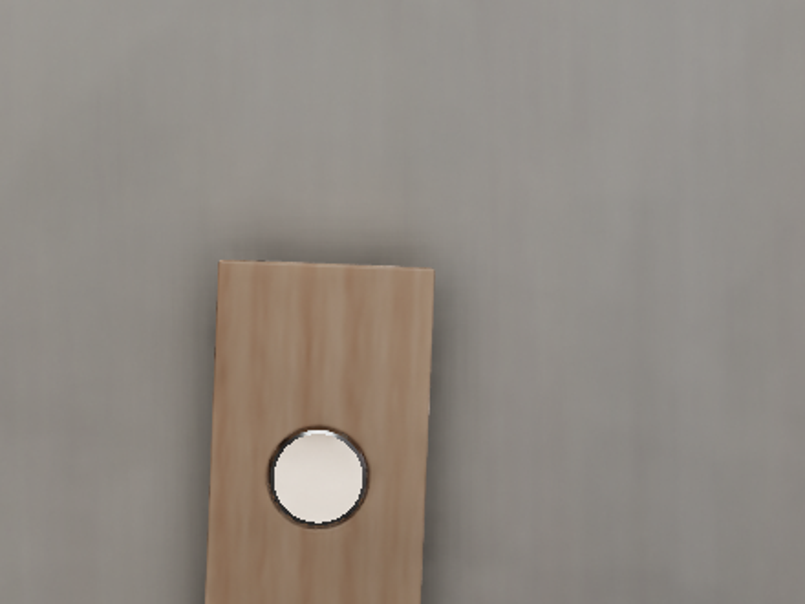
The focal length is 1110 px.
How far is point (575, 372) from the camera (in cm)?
9.7
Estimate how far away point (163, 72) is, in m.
0.10
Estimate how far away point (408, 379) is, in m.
0.09
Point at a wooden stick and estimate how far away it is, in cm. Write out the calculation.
Position in the image: (293, 407)
Opposite edges: (210, 485), (426, 493)
Apparent size = √((426 - 210)² + (493 - 485)²) = 216 px
Physical size ≈ 1.7 cm
Distance from the camera = focal length · physical size / apparent size = 1110 · 1.7 / 216 = 8.7 cm
